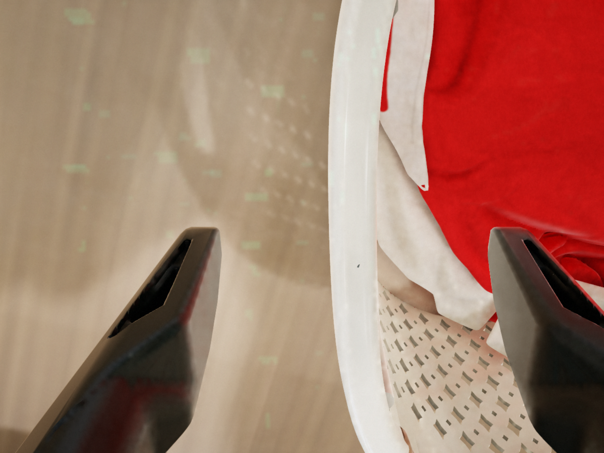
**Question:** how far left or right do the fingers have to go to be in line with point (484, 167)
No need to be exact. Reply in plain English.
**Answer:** Close to 0.05 m right.

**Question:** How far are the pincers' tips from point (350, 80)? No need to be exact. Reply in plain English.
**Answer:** 0.04 m away.

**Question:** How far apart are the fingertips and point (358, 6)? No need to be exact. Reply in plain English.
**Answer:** Approximately 0.05 m.

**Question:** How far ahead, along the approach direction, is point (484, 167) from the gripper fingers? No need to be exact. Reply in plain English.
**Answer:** Estimated 0.11 m.

